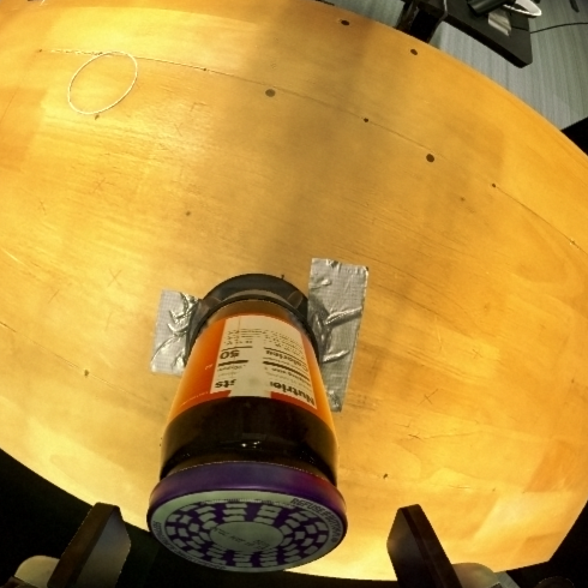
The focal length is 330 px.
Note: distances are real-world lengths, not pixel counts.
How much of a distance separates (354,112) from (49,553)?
0.76 m

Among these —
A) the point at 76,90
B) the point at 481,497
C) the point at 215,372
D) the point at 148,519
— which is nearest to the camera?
the point at 148,519

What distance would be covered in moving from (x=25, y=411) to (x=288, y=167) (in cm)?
34.9

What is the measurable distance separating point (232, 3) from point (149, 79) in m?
0.13

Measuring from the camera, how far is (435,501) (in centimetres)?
28.2

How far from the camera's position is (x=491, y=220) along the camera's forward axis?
28.1 centimetres

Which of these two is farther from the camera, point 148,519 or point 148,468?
point 148,468

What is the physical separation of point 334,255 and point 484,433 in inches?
9.68

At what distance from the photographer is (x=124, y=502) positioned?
9.87 inches

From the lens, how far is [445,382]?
0.28 m

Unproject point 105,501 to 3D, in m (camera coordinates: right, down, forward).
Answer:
(-0.184, 0.215, 0.249)

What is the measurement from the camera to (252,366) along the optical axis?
0.12 m

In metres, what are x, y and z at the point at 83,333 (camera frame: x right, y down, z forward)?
(-0.183, 0.036, 0.245)

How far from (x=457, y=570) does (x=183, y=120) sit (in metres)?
0.33

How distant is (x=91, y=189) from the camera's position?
24.3 centimetres

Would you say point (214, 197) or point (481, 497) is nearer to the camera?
point (214, 197)

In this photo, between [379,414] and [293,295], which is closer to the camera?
[293,295]

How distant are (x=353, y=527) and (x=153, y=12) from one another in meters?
0.59

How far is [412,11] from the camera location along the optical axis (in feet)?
1.00

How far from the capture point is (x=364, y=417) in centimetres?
27.1

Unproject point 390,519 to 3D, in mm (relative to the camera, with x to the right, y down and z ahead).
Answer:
(105, 232, 278)

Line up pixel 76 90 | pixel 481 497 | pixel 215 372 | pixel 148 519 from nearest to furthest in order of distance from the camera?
pixel 148 519 < pixel 215 372 < pixel 76 90 < pixel 481 497

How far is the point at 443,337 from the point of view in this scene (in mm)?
277
